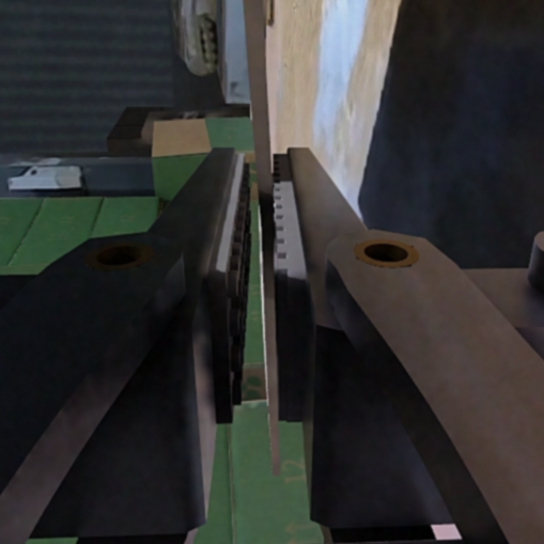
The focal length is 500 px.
**Question:** Is the spot at pixel (381,233) nearer than 4 inches to the camera or not? Answer yes or no.
**Answer:** Yes

**Question:** What's farther from the viewpoint: the spot at pixel (488,260) or the spot at pixel (531,284)?
**Answer:** spot at pixel (488,260)

**Question:** Next: the spot at pixel (540,136) or the spot at pixel (207,288), which is closer to the camera?
**Answer:** spot at pixel (207,288)

**Question:** Can you tell how far the spot at pixel (294,10) is from the camera (inches)? Just the number.
**Answer:** 20.1

**Question:** the depth at the spot at pixel (277,463) (inches)? Just the number.
**Answer:** 6.8

**Question:** How long would a straight line from the spot at pixel (540,136) to the spot at pixel (531,284) be (inches)? Just the number.
**Answer:** 4.8

**Question:** Distance, the spot at pixel (294,10) to the spot at pixel (277,463) (inches)? Just the number.
**Answer:** 18.9

